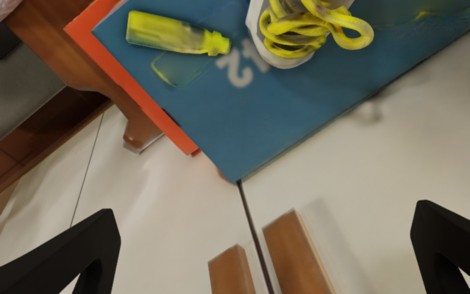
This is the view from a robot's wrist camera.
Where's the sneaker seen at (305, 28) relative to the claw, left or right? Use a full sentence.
To reach the sneaker seen at (305, 28), the hand has to go right.
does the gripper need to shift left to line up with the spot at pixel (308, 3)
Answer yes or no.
no
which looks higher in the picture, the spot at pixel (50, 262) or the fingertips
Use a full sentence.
In the picture, the fingertips appear higher than the spot at pixel (50, 262).
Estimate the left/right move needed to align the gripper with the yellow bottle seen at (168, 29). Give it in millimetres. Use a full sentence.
The lateral move that lines the hand up with the yellow bottle seen at (168, 29) is 73 millimetres left.
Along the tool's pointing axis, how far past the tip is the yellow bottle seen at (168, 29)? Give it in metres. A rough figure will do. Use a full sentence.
In the pointing direction, the distance still to close between the jaws and the yellow bottle seen at (168, 29) is 0.24 metres.
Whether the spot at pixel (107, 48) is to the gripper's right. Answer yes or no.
no
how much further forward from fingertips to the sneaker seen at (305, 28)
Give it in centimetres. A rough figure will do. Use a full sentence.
Along where the gripper points, the separation between its tips and the sneaker seen at (305, 28) is 19 centimetres.
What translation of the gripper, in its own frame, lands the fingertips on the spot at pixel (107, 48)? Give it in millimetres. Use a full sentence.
In the end effector's own frame, reaching the spot at pixel (107, 48) takes a move of 128 millimetres left, 18 millimetres down and 238 millimetres forward.
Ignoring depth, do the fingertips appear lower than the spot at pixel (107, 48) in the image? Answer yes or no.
Yes.
